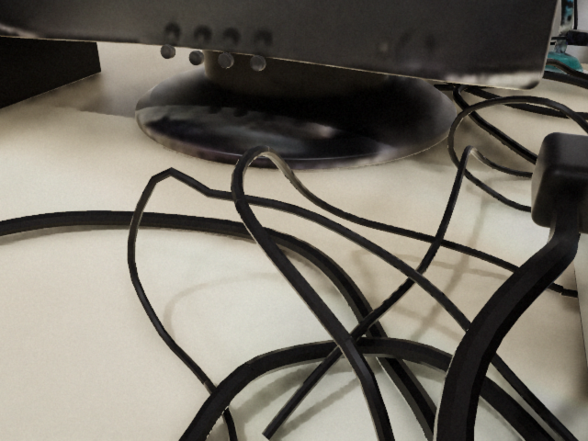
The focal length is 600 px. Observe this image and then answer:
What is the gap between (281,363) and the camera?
19.6 cm

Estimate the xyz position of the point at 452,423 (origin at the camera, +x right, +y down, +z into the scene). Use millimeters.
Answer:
(30, 38, 114)

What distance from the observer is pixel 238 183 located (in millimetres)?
153

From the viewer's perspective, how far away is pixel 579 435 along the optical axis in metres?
0.19

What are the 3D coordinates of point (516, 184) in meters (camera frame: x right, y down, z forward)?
(0.134, -0.022, 0.363)

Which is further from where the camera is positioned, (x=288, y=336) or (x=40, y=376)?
(x=288, y=336)

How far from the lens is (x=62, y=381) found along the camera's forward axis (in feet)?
0.67

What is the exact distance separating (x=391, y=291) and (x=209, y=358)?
0.284 ft

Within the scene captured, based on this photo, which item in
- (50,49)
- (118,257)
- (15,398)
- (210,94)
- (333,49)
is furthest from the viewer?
(50,49)

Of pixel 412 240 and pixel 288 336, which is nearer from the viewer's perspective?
pixel 288 336

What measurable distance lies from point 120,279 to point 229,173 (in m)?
0.12

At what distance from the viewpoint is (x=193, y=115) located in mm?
403

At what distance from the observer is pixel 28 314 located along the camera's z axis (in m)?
0.24

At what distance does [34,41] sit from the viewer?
490 millimetres

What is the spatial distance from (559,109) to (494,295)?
0.16m

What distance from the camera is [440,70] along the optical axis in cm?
30.7

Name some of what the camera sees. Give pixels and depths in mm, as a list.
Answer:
- cord [202,421]: 176 mm
- long black cable [84,219]: 293 mm

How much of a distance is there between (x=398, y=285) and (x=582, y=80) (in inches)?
14.58
